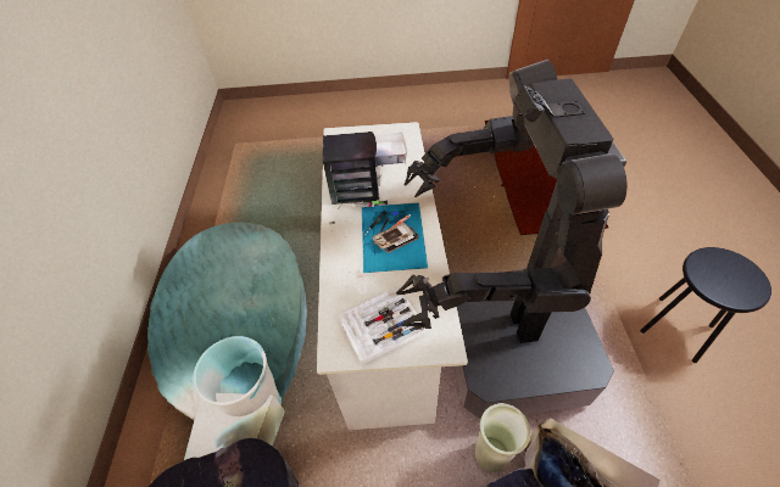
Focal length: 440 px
Edge to edge, the blue mat near column 402, row 257 spans about 0.23 m.
The width across the round yellow-green bin near column 495, row 436 works out to 0.17 m.
The estimated distance from the round yellow-green bin near column 495, row 436 to the white tool tray near column 366, row 309 is 0.90 m.
